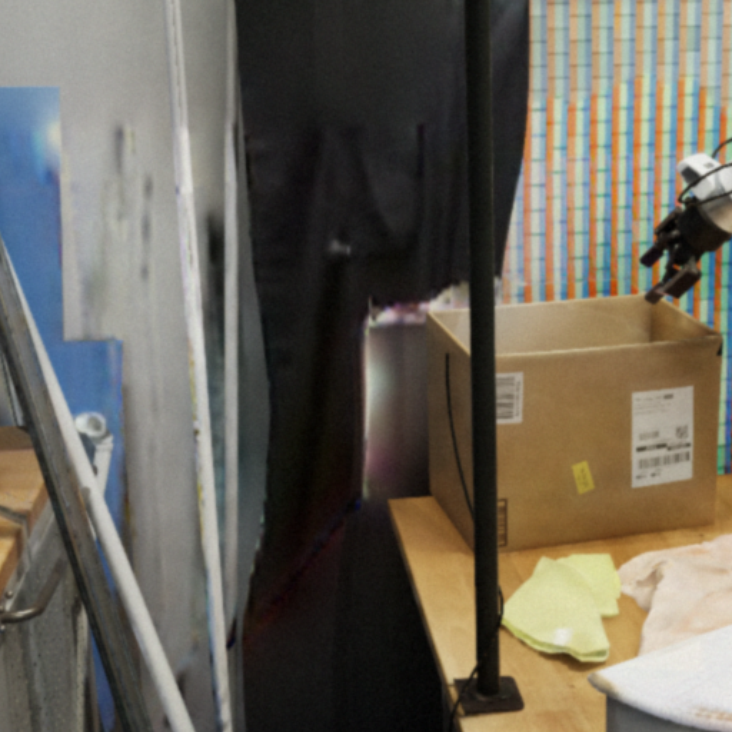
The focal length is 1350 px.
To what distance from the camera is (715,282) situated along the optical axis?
2.45m

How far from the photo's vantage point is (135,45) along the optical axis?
92.31 inches

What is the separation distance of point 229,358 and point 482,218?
982 millimetres

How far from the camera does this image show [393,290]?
7.610ft

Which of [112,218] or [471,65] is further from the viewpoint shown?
[112,218]

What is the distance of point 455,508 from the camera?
2110 millimetres

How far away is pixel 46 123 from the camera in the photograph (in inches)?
92.23

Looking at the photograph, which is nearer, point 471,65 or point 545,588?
point 471,65

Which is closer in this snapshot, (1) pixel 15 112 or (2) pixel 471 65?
(2) pixel 471 65

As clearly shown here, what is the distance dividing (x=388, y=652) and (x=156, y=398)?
63.2 centimetres

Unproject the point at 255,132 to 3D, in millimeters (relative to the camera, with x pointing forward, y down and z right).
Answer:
(2225, -385, -182)

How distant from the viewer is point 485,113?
1.43 metres

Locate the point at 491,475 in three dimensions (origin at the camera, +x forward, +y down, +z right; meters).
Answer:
(1.556, 0.126, 0.145)

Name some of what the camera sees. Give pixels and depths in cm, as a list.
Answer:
- yellow towel (552,625): 177.4 cm

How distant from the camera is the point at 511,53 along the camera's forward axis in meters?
2.19

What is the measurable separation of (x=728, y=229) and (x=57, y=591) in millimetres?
1211

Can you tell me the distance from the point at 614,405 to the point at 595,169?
56.9 cm

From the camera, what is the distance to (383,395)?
2380 mm
